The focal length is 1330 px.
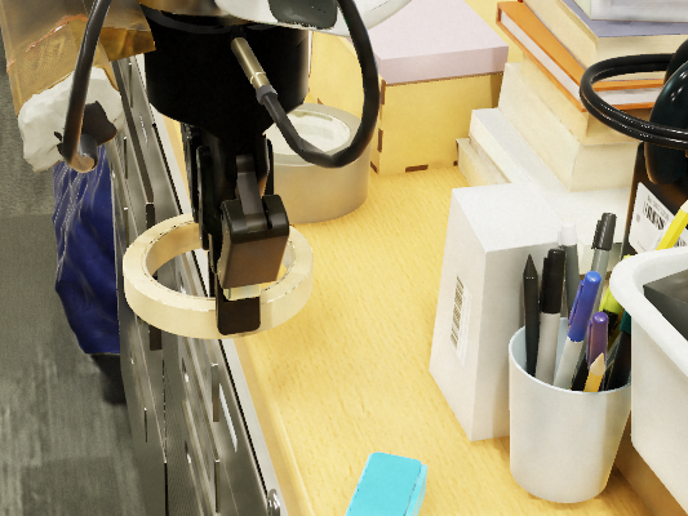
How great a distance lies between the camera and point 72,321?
95.99 inches

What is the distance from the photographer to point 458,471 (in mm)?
731

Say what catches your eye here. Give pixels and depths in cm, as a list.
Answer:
- masking tape roll (159, 248): 73.1 cm
- black pen (528, 274): 69.3 cm
- pen cup (581, 444): 68.3 cm

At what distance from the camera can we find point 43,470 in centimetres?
219.2

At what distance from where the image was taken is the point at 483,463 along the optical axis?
73.8 centimetres

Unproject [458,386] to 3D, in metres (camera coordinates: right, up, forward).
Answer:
(0.065, -0.073, 0.760)

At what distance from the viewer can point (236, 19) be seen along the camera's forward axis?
56.7 cm

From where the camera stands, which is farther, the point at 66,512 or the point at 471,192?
the point at 66,512

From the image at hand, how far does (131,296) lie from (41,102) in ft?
0.681

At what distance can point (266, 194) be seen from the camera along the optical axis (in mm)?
630

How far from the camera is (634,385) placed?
2.109ft

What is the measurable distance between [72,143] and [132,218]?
3.477 feet

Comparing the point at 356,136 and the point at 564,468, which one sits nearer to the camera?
the point at 356,136

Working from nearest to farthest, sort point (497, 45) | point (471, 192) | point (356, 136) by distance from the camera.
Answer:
point (356, 136), point (471, 192), point (497, 45)

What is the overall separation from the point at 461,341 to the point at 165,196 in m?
0.520

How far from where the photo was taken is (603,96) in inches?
33.20

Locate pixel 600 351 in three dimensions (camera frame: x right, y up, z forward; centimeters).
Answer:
(12.4, -4.5, 64.7)

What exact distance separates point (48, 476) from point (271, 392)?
1487 millimetres
